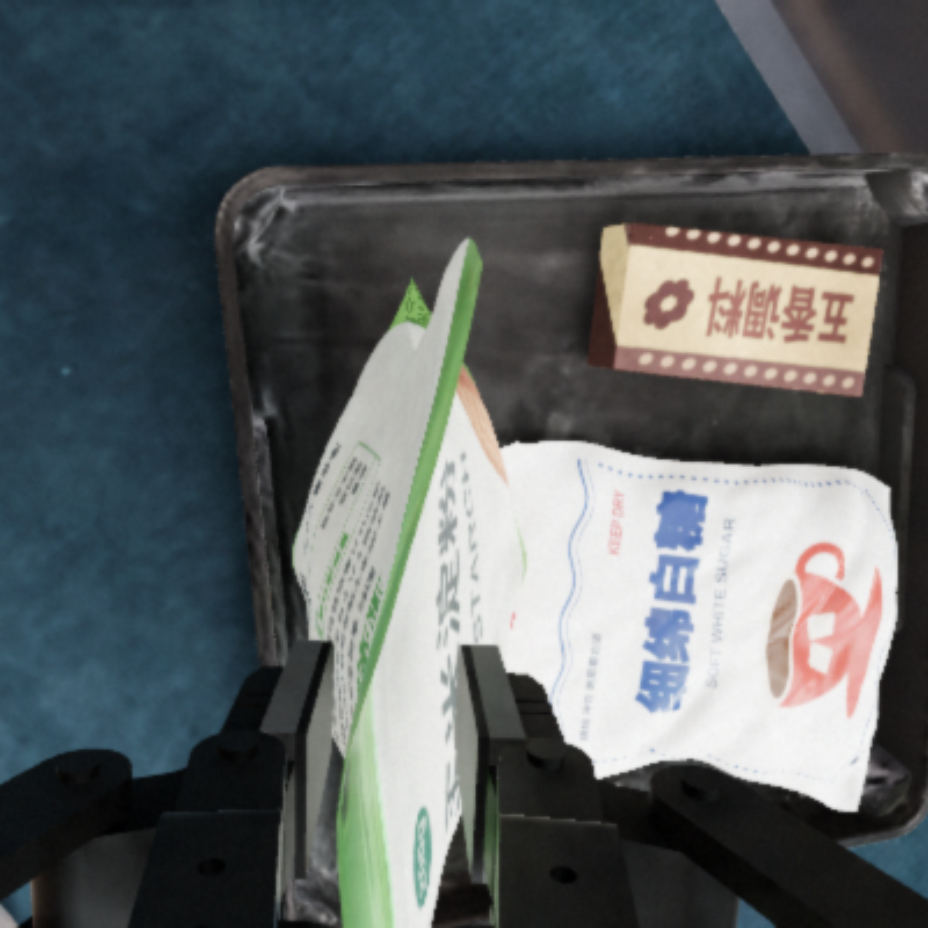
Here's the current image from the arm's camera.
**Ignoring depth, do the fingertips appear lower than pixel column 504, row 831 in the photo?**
no

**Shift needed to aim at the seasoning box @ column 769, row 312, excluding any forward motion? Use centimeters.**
right 13.7cm, up 6.8cm

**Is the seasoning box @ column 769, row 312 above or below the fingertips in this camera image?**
above

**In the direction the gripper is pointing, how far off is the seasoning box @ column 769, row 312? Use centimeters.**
18.6cm

